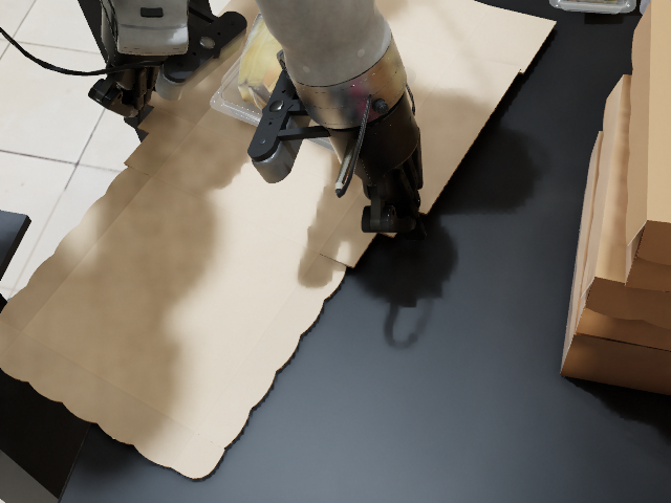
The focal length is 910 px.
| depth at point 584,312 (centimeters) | 71.5 |
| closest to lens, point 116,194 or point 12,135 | point 116,194 |
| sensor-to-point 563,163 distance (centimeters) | 93.3 |
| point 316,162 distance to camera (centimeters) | 95.9 |
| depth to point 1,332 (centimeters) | 88.6 |
